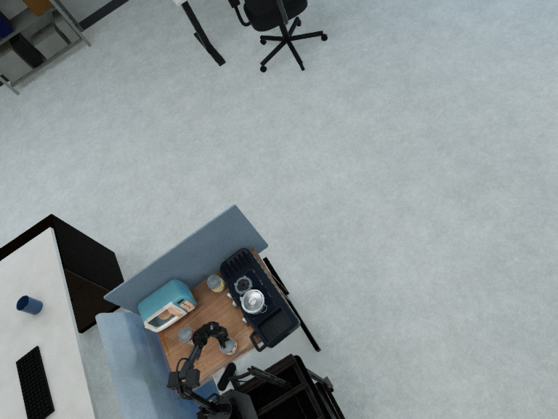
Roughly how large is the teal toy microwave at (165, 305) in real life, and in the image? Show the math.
Actual size ≈ 23.4 cm
Edge pixels: (143, 321), (189, 289)
Size in the image = √((189 − 143)² + (321 − 289)²) = 56 px
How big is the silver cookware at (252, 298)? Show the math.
Actual size ≈ 10.1 cm
Edge pixels: (252, 289), (252, 313)
Size in the image = 313 − 289 = 24 px
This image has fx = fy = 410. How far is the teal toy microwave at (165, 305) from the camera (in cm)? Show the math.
Distance from the camera = focal length × actual size / size in the image = 410 × 23.4 / 56 = 171.3 cm
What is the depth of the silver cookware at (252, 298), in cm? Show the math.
Distance from the camera = focal length × actual size / size in the image = 410 × 10.1 / 24 = 172.5 cm
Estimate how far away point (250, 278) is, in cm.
182.8
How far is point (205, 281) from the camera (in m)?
1.944
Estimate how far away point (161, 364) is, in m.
1.925
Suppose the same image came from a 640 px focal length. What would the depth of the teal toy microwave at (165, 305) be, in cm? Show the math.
Distance from the camera = focal length × actual size / size in the image = 640 × 23.4 / 56 = 267.4 cm
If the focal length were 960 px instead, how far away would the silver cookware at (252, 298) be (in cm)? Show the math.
Distance from the camera = focal length × actual size / size in the image = 960 × 10.1 / 24 = 404.0 cm
